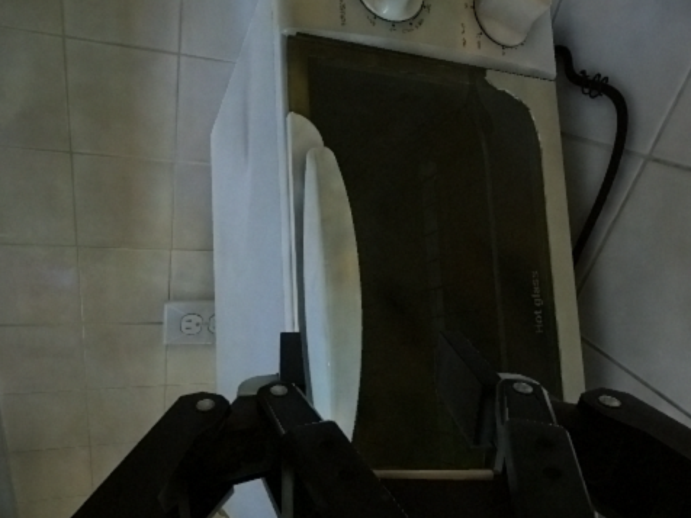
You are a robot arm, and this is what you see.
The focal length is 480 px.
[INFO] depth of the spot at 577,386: 0.291 m.
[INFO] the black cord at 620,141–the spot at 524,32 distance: 0.086 m.
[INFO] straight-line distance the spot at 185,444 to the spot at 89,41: 0.516 m.
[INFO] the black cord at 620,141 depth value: 0.314 m.
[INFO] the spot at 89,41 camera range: 0.482 m.
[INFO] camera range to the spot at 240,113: 0.346 m.
